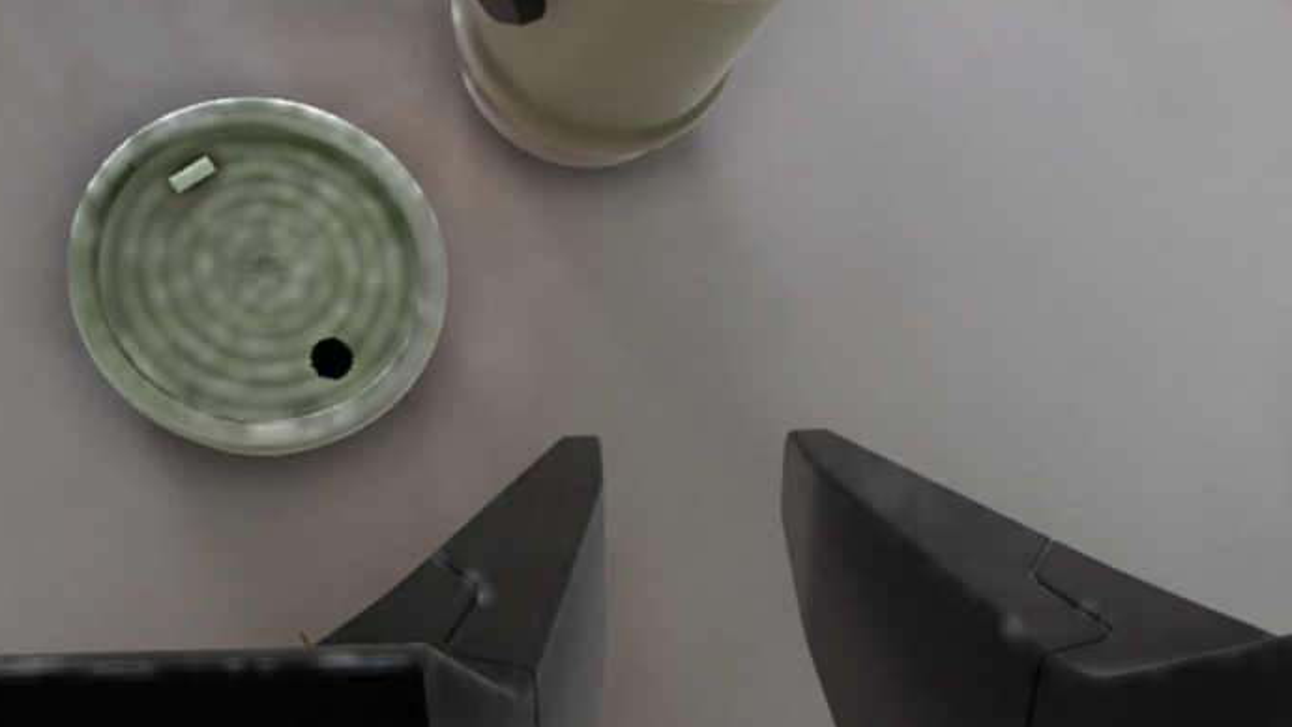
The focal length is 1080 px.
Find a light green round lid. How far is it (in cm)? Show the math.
Location: (248, 334)
Edge pixels: (67, 276), (447, 276)
Span in pixels = 447 - 67 = 380 px
Actual span: about 5.0 cm
Distance from the camera = focal length * actual span / span in pixels = 1080 * 5.0 / 380 = 14.2 cm
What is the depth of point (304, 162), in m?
0.155
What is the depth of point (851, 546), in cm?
8.8
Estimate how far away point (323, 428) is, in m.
0.146
